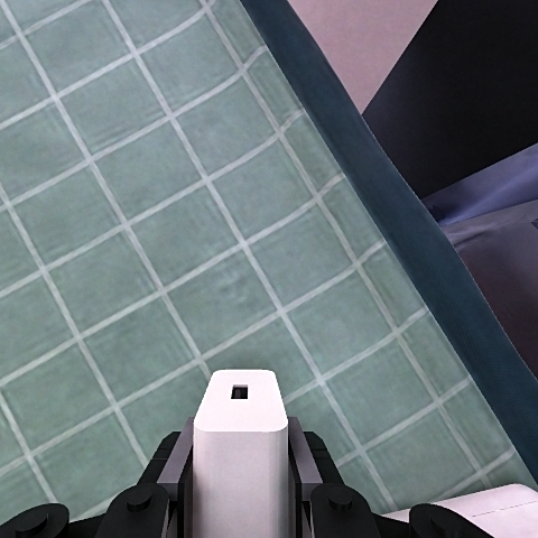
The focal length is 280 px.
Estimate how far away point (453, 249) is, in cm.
14.3
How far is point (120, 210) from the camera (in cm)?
14.2
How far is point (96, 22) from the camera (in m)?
0.147
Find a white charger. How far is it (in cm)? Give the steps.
Position in the image: (249, 438)
Edge pixels: (192, 453), (288, 453)
Apparent size = 288 - 192 = 96 px
Real size ≈ 2.5 cm
Depth = focal length × real size / apparent size = 280 × 2.5 / 96 = 7.3 cm
